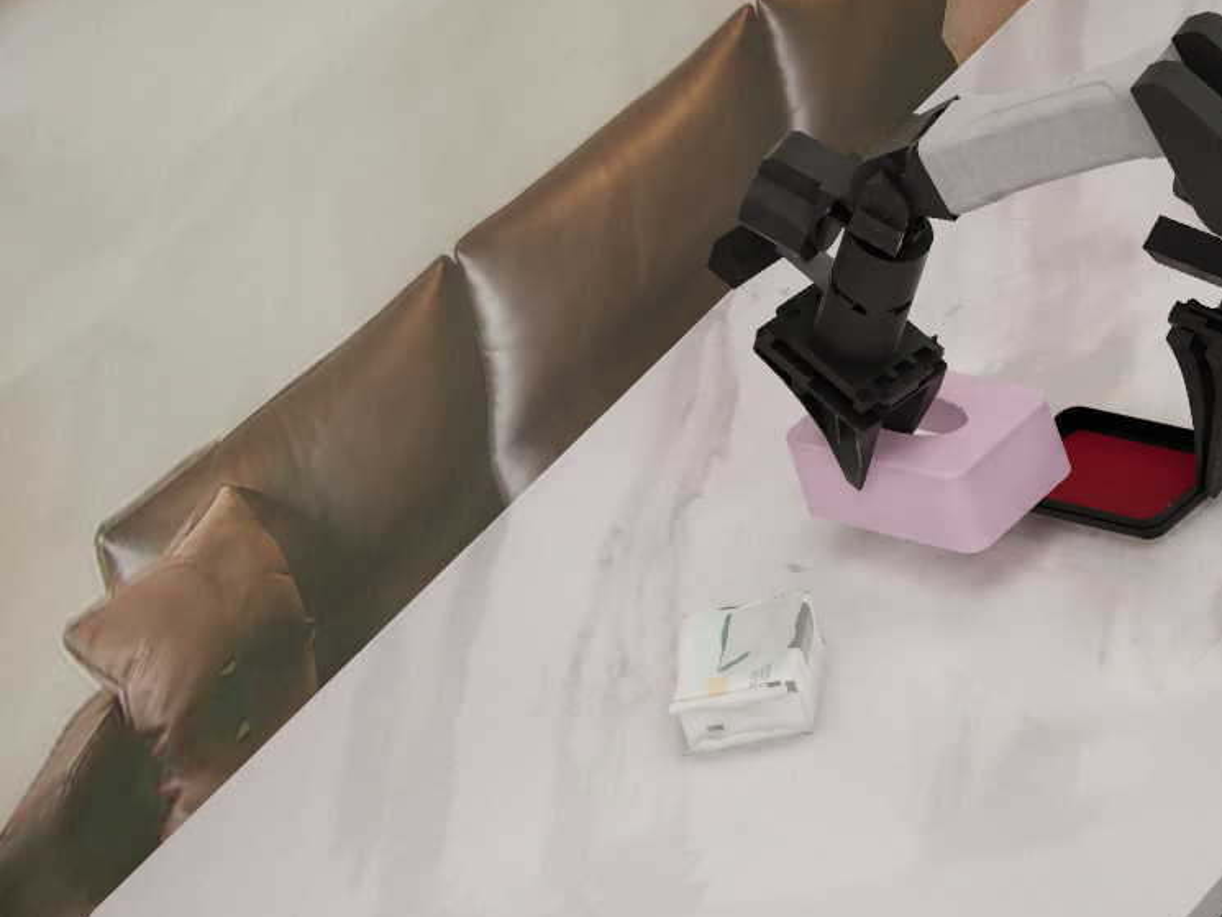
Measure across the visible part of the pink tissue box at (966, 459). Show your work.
True span: about 18.4 cm
Edge pixels: (807, 510), (1057, 430)
Span in the image = sqrt((1057 - 807)^2 + (510 - 430)^2) = 262 px
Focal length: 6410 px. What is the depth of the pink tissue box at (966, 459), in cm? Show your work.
Distance from the camera = focal length * true span / span in the image = 6410 * 18.4 / 262 = 450.2 cm
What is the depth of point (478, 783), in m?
4.210
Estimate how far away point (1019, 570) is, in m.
4.266
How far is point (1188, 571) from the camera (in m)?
4.208
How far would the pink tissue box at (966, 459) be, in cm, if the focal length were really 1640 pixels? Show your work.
Distance from the camera = focal length * true span / span in the image = 1640 * 18.4 / 262 = 115.2 cm
